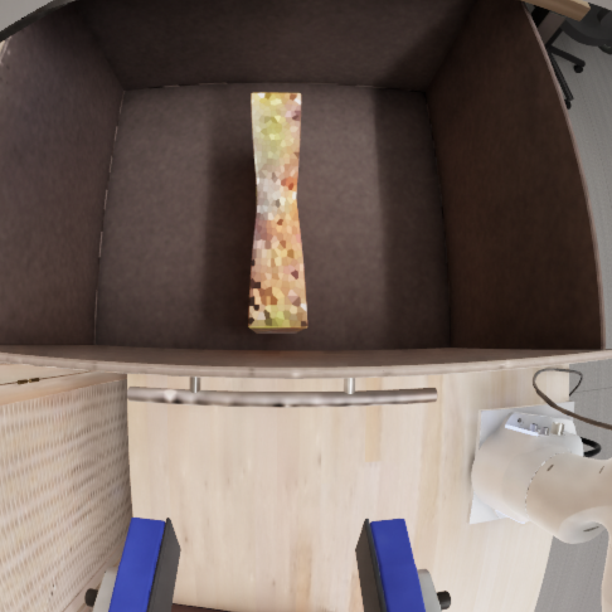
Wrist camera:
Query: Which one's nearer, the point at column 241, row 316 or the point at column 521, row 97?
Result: point at column 521, row 97
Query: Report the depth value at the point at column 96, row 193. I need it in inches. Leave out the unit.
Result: 12.7
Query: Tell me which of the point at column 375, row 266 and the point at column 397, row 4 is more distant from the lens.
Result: point at column 375, row 266
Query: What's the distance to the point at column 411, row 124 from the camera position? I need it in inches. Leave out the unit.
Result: 14.8
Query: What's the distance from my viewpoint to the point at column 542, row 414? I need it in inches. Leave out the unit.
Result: 23.6
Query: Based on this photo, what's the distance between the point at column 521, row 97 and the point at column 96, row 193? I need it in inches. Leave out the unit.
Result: 14.0
